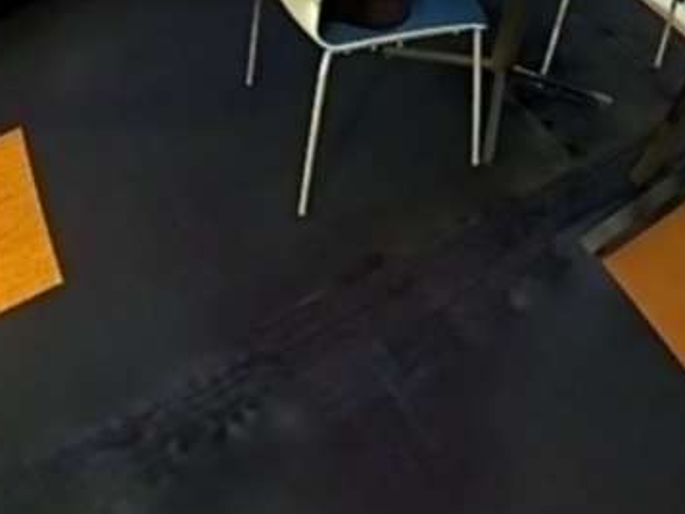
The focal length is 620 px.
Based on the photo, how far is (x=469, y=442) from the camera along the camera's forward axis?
126.6 centimetres

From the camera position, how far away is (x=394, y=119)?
5.688 ft

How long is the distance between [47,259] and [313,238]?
27.48 inches

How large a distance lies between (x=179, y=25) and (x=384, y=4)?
107.7cm

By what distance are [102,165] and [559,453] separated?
138.8 centimetres

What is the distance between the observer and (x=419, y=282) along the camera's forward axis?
1464 mm

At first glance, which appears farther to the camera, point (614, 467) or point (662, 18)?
point (662, 18)

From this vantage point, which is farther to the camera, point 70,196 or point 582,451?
point 70,196

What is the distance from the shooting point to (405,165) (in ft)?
5.403

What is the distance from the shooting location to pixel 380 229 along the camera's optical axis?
1541 mm

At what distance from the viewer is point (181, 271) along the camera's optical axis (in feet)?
4.832

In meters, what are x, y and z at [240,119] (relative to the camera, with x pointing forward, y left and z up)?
(1.728, 0.293, 0.391)

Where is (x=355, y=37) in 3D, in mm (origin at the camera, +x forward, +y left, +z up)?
(1217, -25, 451)

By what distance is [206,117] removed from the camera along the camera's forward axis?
5.682 ft

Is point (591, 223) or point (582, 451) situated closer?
point (582, 451)

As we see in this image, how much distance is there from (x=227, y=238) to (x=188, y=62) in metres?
0.691

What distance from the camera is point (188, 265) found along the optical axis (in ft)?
4.860

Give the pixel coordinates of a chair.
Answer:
(444, 0)
